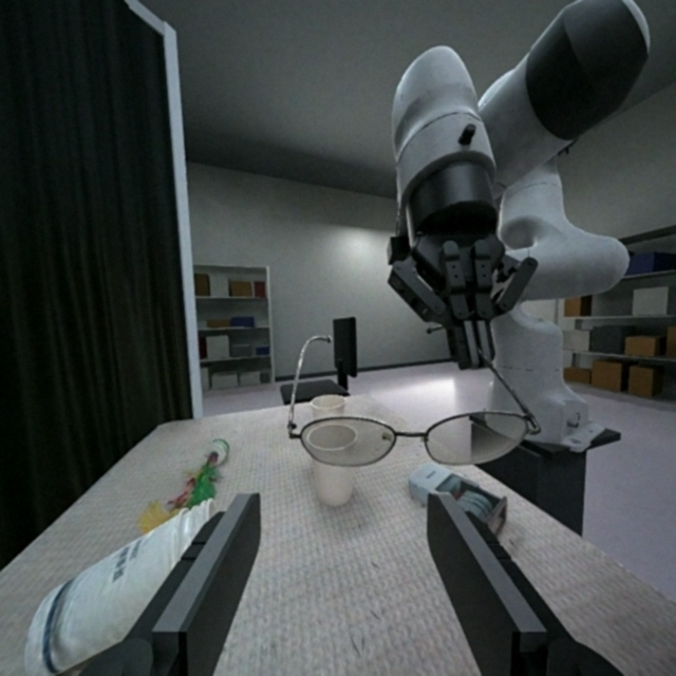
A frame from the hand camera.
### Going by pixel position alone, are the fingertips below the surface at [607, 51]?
Yes.

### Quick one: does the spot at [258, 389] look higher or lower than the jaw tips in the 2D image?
The spot at [258, 389] is higher in the 2D image.

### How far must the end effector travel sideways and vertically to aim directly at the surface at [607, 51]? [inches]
8.3 inches right and 11.2 inches up in the gripper's frame.

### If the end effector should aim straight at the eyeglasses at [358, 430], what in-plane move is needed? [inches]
Move 0.3 inches right and 0.6 inches up to align with the eyeglasses.

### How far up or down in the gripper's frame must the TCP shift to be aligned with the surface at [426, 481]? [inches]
The up/down move of the end effector in its own frame that lines it up with the surface at [426, 481] is 5.8 inches down.

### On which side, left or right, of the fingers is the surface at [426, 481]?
From what I can see, right.

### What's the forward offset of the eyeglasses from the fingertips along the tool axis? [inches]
1.4 inches along the approach axis.

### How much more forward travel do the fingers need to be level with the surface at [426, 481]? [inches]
Around 8.7 inches to go.

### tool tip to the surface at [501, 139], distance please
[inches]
The surface at [501, 139] is 14.1 inches away.

